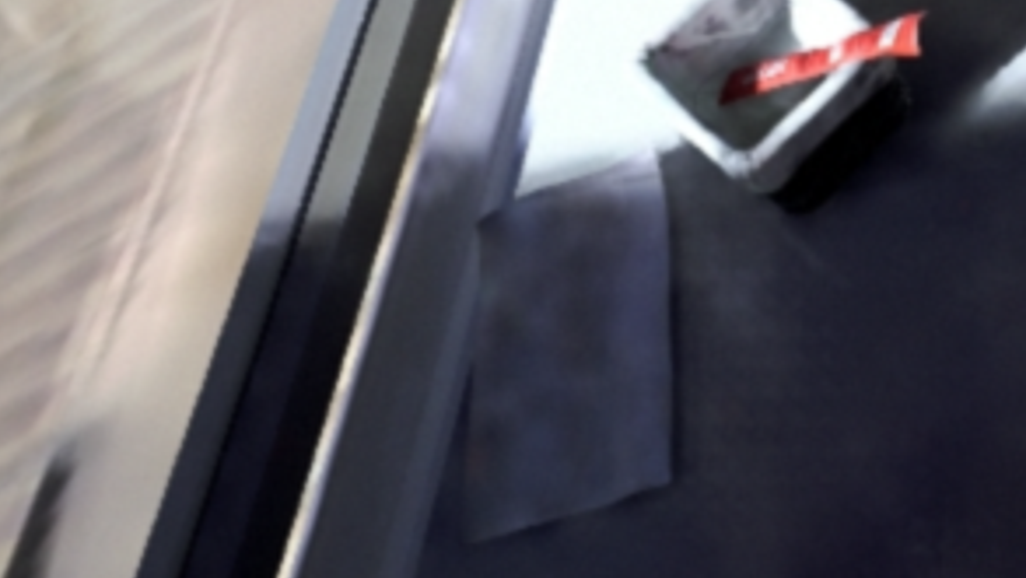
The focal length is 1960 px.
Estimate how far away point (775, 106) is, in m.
1.473
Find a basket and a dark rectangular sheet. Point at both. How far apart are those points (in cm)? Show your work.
Basket: pixel (835, 159), depth ~ 139.7 cm
Dark rectangular sheet: pixel (590, 274), depth ~ 149.7 cm
Gap in the image plane ~ 20.8 cm
Depth gap = 149.7 - 139.7 = 10.0 cm
Straight-line distance = sqrt(gap in the image plane**2 + depth gap**2) = sqrt(20.8**2 + 10.0**2) = 23.1 cm
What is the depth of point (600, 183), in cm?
152.8
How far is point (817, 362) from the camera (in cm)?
134.0
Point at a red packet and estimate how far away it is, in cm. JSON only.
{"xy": [810, 64], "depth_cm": 139.3}
